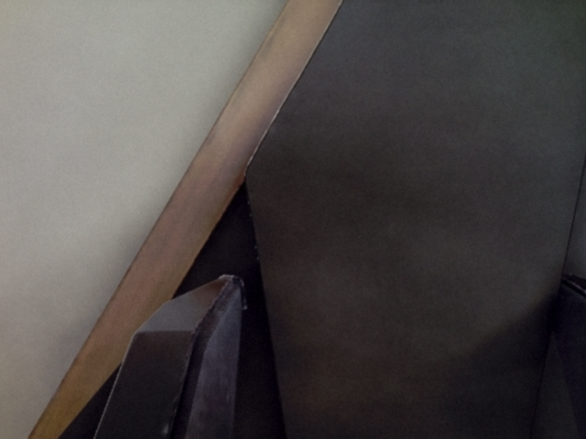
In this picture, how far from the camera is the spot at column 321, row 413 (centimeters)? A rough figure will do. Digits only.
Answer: 11
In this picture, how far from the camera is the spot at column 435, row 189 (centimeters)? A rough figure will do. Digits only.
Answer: 9
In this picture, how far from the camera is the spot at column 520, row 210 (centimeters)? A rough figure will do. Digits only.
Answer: 9
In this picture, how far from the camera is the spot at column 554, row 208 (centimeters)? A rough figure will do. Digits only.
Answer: 9
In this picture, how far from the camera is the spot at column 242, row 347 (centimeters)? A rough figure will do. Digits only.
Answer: 12
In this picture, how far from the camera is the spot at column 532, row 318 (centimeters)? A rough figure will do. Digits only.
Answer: 10
